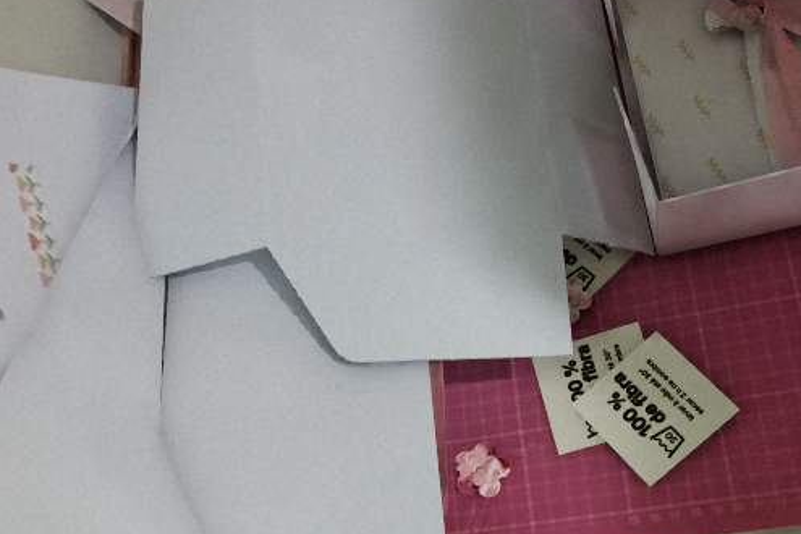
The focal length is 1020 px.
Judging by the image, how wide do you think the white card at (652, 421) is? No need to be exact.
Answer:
2 inches
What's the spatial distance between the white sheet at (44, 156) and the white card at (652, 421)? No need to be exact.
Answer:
14 inches
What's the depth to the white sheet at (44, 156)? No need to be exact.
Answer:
21 inches
